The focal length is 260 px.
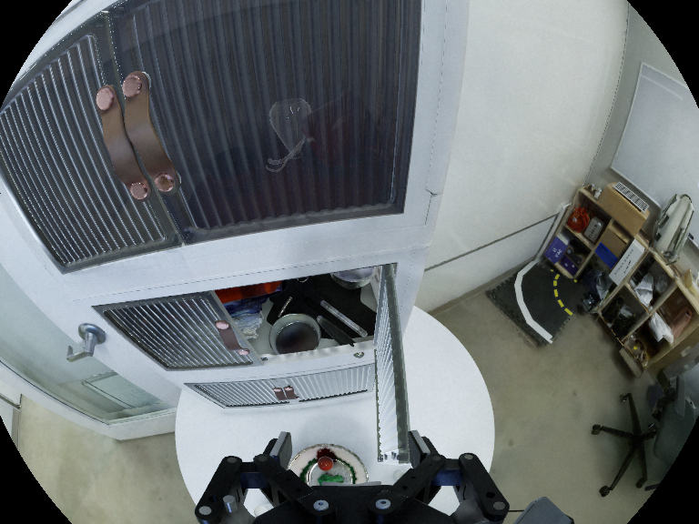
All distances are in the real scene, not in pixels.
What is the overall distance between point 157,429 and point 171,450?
149mm

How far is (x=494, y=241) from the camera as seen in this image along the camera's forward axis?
1.285 m

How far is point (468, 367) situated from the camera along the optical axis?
2.226 feet

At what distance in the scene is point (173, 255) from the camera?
20.1 cm

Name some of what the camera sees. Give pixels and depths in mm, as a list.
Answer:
- office chair (594,431): 871 mm
- dark grey handled utensil (326,325): 451 mm

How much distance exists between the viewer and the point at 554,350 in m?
1.368

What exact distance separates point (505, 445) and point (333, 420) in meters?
1.149

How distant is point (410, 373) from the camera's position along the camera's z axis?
0.682 meters

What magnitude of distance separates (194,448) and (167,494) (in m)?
1.000

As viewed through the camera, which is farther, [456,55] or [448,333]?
[448,333]

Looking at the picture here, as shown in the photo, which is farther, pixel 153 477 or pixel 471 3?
pixel 153 477

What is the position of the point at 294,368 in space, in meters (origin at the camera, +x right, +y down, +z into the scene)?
(-0.094, 0.183, 0.417)

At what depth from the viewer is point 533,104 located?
0.726 m

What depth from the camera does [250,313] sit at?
42.2cm

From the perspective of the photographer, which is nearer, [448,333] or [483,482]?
[483,482]

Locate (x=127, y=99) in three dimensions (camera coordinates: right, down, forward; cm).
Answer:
(-14.0, -10.3, 10.1)

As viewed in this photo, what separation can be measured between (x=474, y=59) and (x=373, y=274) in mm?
684

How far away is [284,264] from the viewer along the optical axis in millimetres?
237
